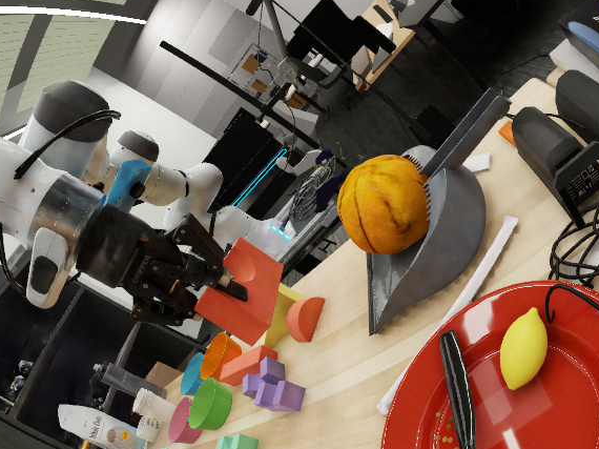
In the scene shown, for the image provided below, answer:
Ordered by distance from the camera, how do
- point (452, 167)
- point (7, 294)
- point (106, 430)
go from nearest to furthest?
point (452, 167) → point (106, 430) → point (7, 294)

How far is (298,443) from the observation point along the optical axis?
415mm

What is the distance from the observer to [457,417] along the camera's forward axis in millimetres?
235

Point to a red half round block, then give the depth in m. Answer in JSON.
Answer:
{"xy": [303, 318], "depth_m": 0.547}

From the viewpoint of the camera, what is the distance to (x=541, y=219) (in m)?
0.310

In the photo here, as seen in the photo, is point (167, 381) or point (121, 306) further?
point (121, 306)

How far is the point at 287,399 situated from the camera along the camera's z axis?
0.453 meters

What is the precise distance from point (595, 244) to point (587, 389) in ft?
0.429

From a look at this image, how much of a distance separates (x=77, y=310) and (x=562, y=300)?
2.257m

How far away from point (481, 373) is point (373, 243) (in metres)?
0.217

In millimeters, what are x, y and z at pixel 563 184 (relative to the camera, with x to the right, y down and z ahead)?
(223, -38, 235)

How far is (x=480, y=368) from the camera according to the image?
0.278m

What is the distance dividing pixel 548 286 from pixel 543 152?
12.6 centimetres

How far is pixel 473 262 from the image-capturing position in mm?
364

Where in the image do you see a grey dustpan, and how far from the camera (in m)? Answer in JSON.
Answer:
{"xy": [418, 267], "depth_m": 0.361}

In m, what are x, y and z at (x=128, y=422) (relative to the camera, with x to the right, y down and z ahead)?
(-1.004, 1.160, 1.653)

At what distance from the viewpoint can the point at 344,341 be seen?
18.78 inches

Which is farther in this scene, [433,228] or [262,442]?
[262,442]

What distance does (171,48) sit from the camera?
120.1 cm
